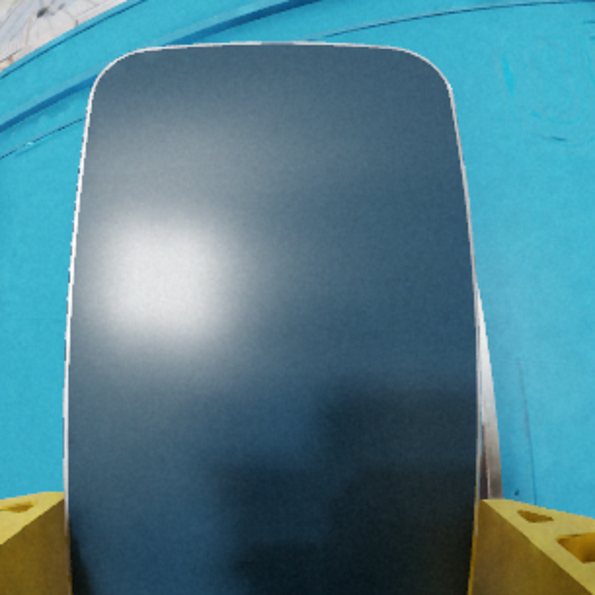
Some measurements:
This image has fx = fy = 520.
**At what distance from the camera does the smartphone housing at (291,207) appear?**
The camera is separated from the smartphone housing at (291,207) by 94 mm.

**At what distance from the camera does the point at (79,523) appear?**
The camera is separated from the point at (79,523) by 80 mm.

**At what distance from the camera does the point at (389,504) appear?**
The camera is separated from the point at (389,504) by 84 mm.

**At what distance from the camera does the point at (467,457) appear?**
The camera is separated from the point at (467,457) by 86 mm.

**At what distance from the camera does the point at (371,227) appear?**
The camera is separated from the point at (371,227) by 94 mm.

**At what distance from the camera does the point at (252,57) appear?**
The camera is separated from the point at (252,57) by 101 mm.

